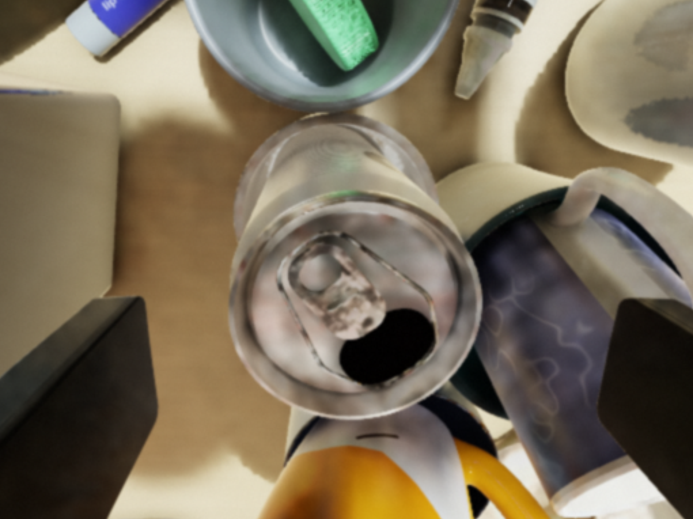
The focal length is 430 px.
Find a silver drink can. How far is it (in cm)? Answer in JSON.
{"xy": [324, 230], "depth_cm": 8.9}
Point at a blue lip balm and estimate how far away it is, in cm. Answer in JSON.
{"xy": [98, 12], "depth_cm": 19.4}
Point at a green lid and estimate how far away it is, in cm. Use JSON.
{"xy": [333, 11], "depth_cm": 15.6}
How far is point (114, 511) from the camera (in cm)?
31.6
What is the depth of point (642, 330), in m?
0.06
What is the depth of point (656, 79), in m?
0.15
